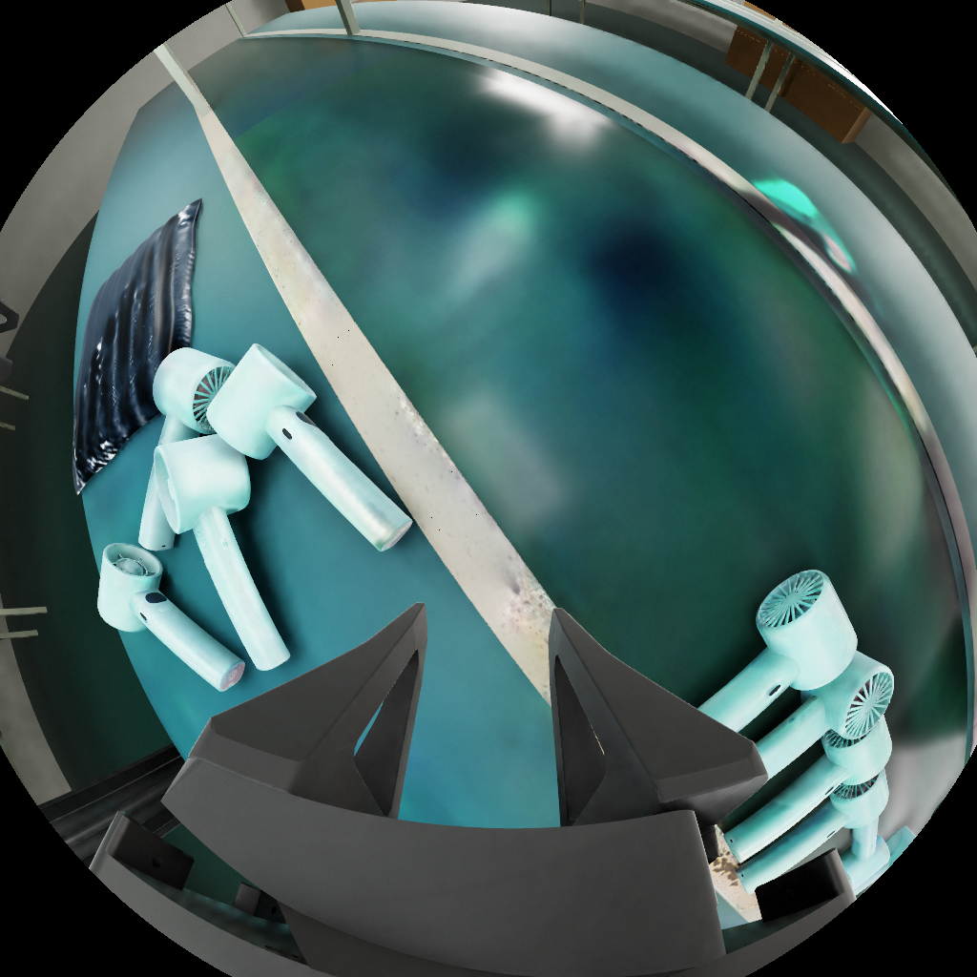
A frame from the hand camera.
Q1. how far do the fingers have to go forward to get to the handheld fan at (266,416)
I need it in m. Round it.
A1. 0.10 metres.

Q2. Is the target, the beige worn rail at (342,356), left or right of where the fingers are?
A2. Left.

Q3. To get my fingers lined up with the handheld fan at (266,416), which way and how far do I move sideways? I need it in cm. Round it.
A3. 13 centimetres to the left.

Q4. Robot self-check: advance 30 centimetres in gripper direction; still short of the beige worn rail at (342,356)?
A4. Nope.

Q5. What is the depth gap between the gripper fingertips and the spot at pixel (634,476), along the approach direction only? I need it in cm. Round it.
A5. 11 centimetres.

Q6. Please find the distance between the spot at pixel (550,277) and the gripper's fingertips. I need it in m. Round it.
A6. 0.22 metres.

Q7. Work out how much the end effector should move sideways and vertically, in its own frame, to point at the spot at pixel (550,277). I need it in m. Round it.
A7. 0.04 metres to the right, 0.13 metres up.

